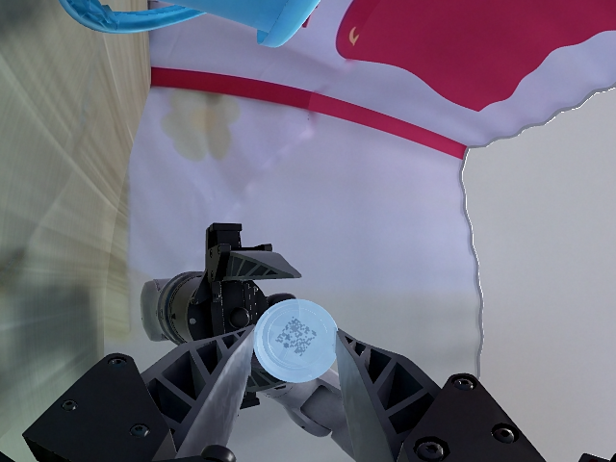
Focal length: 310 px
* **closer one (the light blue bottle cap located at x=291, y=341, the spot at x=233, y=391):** the spot at x=233, y=391
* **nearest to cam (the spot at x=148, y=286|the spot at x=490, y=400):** the spot at x=490, y=400
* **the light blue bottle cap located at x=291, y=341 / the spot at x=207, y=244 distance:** 129mm
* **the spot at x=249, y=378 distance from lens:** 176mm
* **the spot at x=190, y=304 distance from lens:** 206mm
